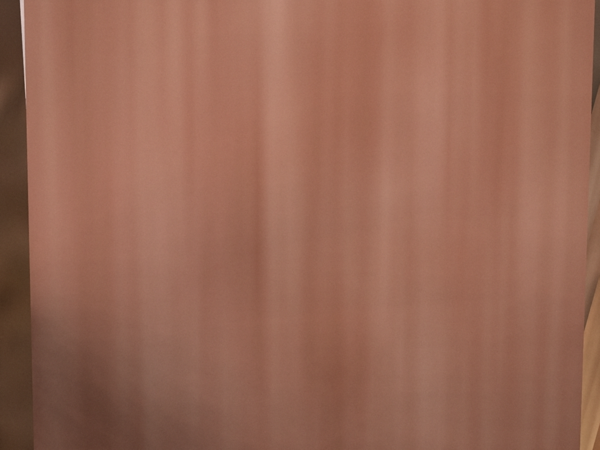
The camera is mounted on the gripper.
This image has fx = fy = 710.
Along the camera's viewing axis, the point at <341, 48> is 3.5 inches out.
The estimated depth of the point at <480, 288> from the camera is 3.6 inches.
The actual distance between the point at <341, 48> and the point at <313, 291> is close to 1.2 inches.
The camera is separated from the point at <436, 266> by 3.6 inches.
